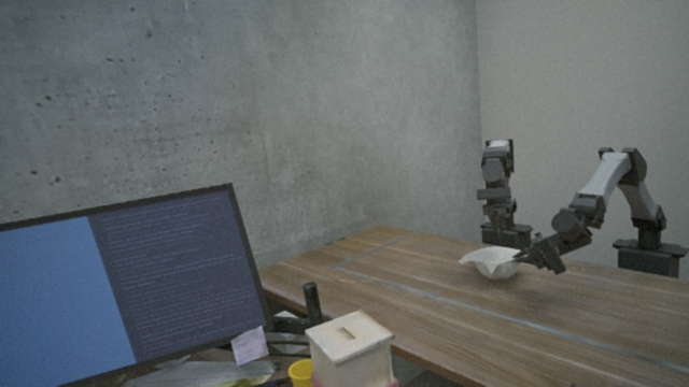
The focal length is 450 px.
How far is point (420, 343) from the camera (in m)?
1.055
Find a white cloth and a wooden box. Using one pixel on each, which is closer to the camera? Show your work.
White cloth: pixel (487, 257), depth ≈ 136.2 cm
Wooden box: pixel (352, 343), depth ≈ 90.6 cm
Comparison: 90.6 < 136.2
Answer: wooden box
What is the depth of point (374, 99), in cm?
199.5
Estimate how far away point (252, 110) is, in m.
1.598
